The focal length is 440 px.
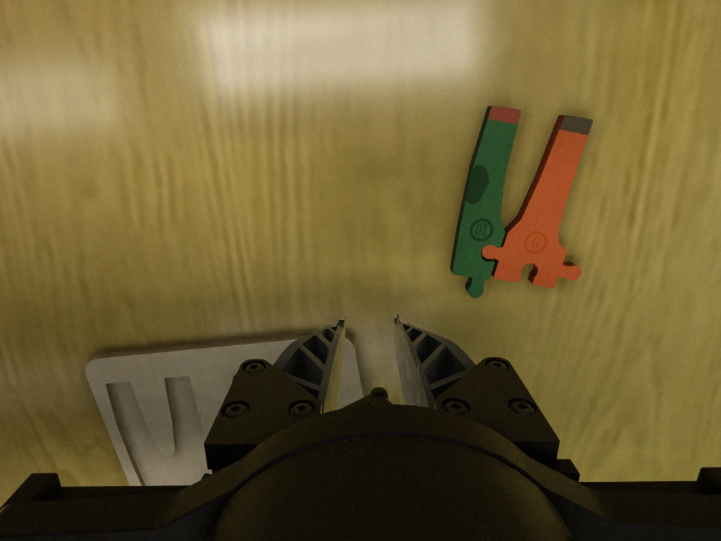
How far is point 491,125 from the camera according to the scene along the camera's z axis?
17.7 centimetres

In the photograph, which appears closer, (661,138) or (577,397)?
(661,138)

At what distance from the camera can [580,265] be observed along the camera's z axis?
20.4 centimetres

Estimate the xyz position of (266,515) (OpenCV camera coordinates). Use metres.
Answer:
(-0.013, 0.033, 0.060)

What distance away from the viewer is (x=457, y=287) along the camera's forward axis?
0.681ft

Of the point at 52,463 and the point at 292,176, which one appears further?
the point at 52,463

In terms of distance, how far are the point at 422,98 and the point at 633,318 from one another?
0.476 feet

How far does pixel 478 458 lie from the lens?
6.7cm

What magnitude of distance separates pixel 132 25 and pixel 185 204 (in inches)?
2.77

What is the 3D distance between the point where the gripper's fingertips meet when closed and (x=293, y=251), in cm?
4.8

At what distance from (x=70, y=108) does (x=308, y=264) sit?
0.380 feet

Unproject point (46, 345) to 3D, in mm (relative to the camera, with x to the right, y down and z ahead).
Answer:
(-155, 37, 218)

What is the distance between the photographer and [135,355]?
8.39 inches

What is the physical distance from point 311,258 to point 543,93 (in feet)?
0.39

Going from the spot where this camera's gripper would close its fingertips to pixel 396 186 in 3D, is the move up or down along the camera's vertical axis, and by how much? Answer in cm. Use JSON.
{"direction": "up", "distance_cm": 5.1}

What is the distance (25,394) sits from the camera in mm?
227

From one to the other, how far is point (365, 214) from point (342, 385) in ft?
0.28

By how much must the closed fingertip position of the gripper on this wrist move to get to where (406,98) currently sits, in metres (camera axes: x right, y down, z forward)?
(0.015, -0.085, 0.002)

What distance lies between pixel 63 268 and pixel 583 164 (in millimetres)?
237

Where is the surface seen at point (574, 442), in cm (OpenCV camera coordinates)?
(11.6, 9.3, 23.9)

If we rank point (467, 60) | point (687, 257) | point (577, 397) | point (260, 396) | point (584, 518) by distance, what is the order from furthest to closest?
1. point (577, 397)
2. point (687, 257)
3. point (467, 60)
4. point (260, 396)
5. point (584, 518)

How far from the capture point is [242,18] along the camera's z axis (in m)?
0.17

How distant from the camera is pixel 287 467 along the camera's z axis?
67mm

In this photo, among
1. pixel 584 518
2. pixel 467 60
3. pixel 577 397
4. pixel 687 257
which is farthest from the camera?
pixel 577 397

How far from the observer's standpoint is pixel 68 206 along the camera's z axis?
194mm

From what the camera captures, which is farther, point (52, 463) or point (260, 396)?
point (52, 463)

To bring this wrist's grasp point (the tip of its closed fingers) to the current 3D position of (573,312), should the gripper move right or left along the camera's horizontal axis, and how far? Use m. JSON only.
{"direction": "right", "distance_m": 0.099}
